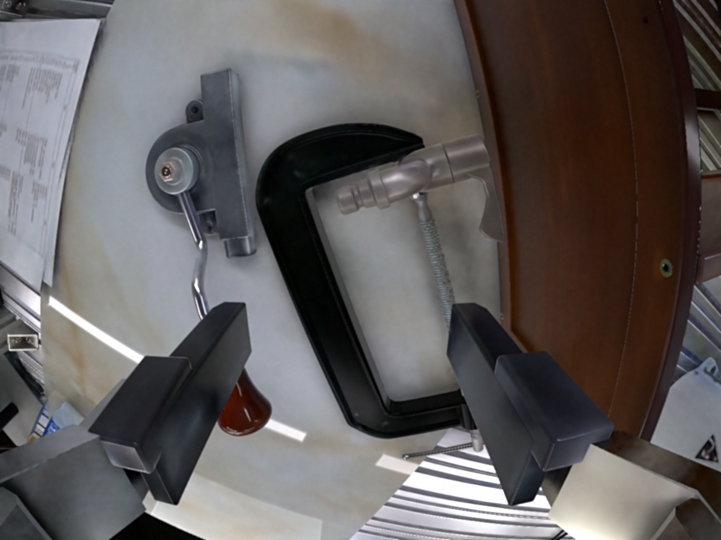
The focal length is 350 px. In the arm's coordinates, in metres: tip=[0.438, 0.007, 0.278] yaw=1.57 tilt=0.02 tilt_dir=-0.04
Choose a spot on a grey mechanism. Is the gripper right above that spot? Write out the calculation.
Grey mechanism: pixel (205, 159)
Going straight down, the gripper lands at: (357, 220)
Error right in the picture ≈ -0.117 m
Error up in the picture ≈ 0.055 m
Picture right, in the arm's axes = (cos(yaw), sin(yaw)) = (cos(1.57), sin(1.57)) = (0.001, 1.000)
Picture up, in the arm's axes = (-sin(yaw), cos(yaw)) = (-1.000, 0.001)
Move = error right · picture right + error up · picture up = -0.117 · (0.001, 1.000) + 0.055 · (-1.000, 0.001) = (-0.055, -0.117) m
Target = tip + move = (0.438, 0.007) + (-0.055, -0.117) = (0.383, -0.110) m
Distance to move = √((-0.055)² + (-0.117)²) = 0.129 m
Lined up (within 0.02 m)? 0.129 ≥ 0.02, so no
